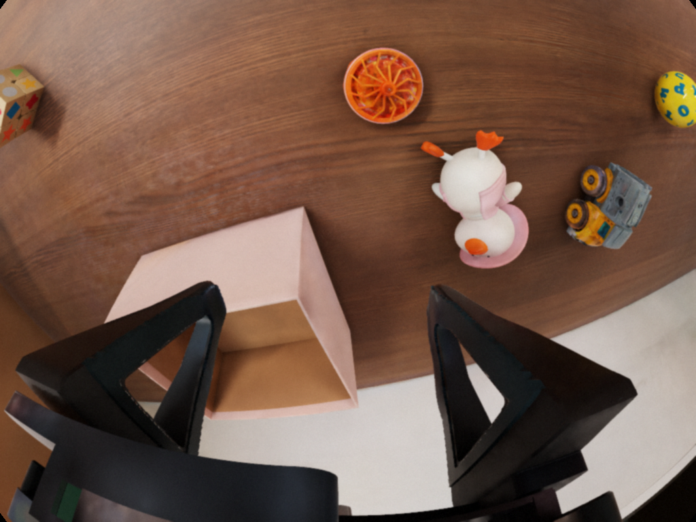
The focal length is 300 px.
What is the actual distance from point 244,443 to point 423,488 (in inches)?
12.11

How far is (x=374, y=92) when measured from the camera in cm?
16.0

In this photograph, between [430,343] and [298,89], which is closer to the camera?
[430,343]

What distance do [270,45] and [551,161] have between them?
26.4cm

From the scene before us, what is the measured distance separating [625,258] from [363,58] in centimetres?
50.6

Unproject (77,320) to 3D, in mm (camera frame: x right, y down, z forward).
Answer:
(-423, 93, 319)

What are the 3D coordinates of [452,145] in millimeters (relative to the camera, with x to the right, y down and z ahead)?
(85, -94, 218)

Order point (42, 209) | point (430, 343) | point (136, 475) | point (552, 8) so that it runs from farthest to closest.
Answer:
1. point (42, 209)
2. point (552, 8)
3. point (430, 343)
4. point (136, 475)

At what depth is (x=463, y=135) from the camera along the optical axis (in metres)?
0.213

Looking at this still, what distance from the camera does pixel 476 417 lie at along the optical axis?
0.080 metres

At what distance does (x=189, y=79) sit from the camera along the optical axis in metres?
0.163

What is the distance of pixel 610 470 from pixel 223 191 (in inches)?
25.51

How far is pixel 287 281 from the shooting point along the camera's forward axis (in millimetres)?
176

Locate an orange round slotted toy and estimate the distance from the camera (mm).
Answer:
(378, 83), 159 mm

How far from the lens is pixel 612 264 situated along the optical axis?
0.344m

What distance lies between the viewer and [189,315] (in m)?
0.084

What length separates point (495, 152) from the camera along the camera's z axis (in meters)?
0.223

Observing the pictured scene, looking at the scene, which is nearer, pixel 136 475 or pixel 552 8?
pixel 136 475
